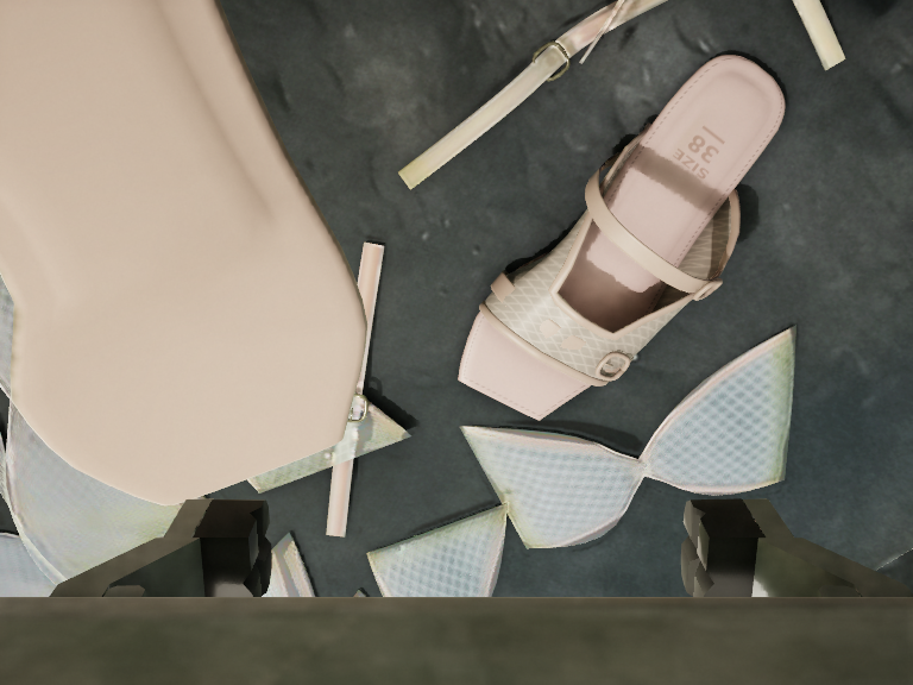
Would you say the buckle strap near 556,48 is less than 23 in from the gripper's fingertips? (yes/no)
Answer: yes
Along the viewing direction, how far away is the point at 90,284 (inches)?
Answer: 8.7 in
Given the gripper's current pointing direction, how far ahead of the fingertips is the pink sandal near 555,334 (inches)?
Answer: 14.8 in
How far forward along the approach axis does the point at 133,123 sit relative to the gripper's fingertips (inches)?
Answer: 1.2 in
How should I move — left/right, up/down — so the gripper aims at the point at 90,284 (inches)?
Answer: left 3.4 in and up 1.4 in
What distance along the pointing axis separates the jaws from the point at 659,17 (inches)?
Answer: 16.4 in
